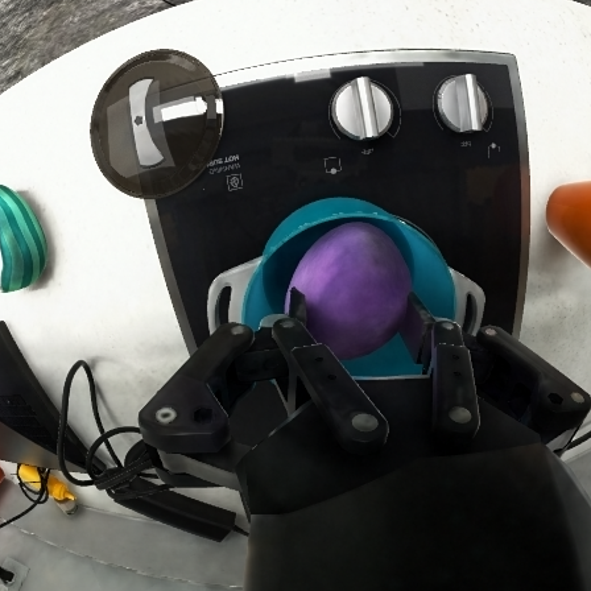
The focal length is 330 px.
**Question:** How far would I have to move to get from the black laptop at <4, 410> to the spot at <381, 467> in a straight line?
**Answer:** 52.4 cm

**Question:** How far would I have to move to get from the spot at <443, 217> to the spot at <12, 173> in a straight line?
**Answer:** 37.8 cm

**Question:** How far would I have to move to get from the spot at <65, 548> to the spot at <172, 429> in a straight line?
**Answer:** 61.4 cm

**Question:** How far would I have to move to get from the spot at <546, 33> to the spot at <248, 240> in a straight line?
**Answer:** 31.0 cm

